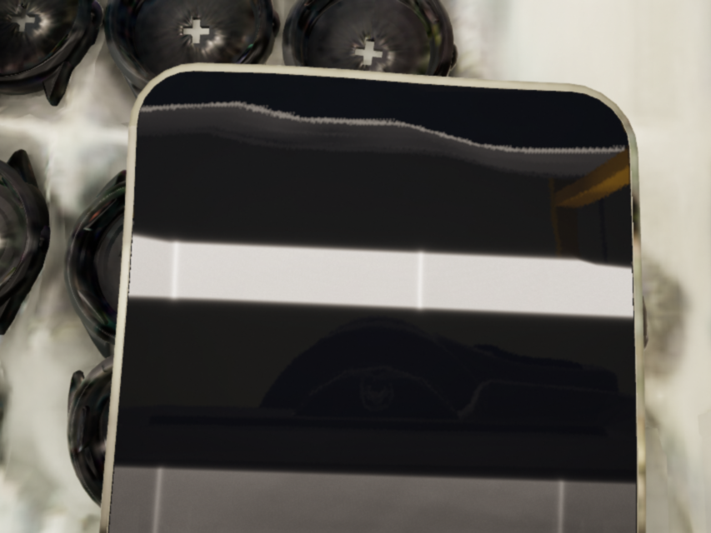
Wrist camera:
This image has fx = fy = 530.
> Say which is nearer to the lens: point (687, 286) or point (207, 187).
Going with point (207, 187).
> how much behind point (414, 348) is point (100, 414)
Something like 6.7 centimetres.
> What depth does the camera see point (536, 442) at?
Maybe 7.0 centimetres.
> How far is point (414, 348) located from point (687, 286)?
Approximately 9.5 centimetres.
